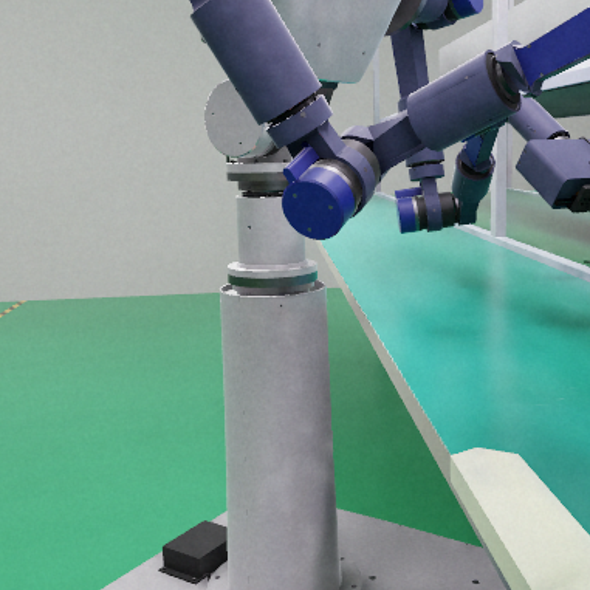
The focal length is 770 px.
### For this photo, is the spot at pixel (404, 502) or the spot at pixel (268, 561) closer to the camera?
1) the spot at pixel (268, 561)
2) the spot at pixel (404, 502)
1

### Which is nearer to us in this shot, the spot at pixel (513, 417) or the spot at pixel (284, 233)?
1) the spot at pixel (284, 233)
2) the spot at pixel (513, 417)
2

### which is nearer, the spot at pixel (542, 576) or the spot at pixel (445, 417)
1) the spot at pixel (445, 417)
2) the spot at pixel (542, 576)
2

### Tell me how far into the scene the spot at pixel (558, 457) sits, measured from the camera.
1) 56.4 cm
2) 98.8 cm
1

